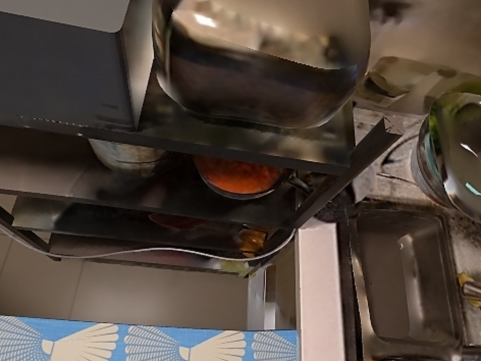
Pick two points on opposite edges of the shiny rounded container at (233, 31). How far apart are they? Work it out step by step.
Physical size ~ 26.4 cm
Opposite edges: (151, 31), (370, 31)
Size in pixels = 370 - 151 = 219 px
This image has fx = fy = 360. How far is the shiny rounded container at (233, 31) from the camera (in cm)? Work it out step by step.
Distance = focal length * physical size / size in pixels = 360 * 26.4 / 219 = 43.4 cm
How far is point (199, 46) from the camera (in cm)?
40.0
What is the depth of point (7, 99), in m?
0.469
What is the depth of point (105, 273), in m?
1.523
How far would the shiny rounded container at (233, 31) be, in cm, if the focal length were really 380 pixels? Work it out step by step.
Distance = focal length * physical size / size in pixels = 380 * 26.4 / 219 = 45.8 cm
